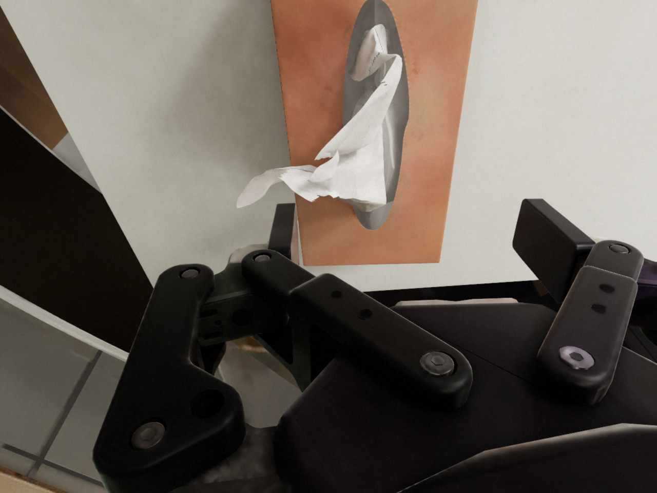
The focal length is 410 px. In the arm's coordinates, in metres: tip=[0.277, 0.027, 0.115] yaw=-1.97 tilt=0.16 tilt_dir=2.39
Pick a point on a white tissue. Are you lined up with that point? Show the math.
White tissue: at (325, 178)
Spot straight below the gripper: (380, 108)
Offset right in the picture ~ -0.032 m
Offset up in the picture ~ 0.001 m
Picture right, in the arm's axes = (cos(yaw), sin(yaw)) = (cos(-1.97), sin(-1.97)) = (-0.389, -0.921)
Picture up, in the arm's axes = (-sin(yaw), cos(yaw)) = (0.921, -0.389)
Move = offset right * picture right + offset up * picture up = -0.032 * (-0.389, -0.921) + 0.001 * (0.921, -0.389) = (0.013, 0.029) m
Target = tip + move = (0.277, 0.027) + (0.013, 0.029) = (0.290, 0.056) m
Distance to move = sqrt(0.013**2 + 0.029**2) = 0.032 m
Lined up (within 0.02 m)? 0.032 >= 0.02, so no
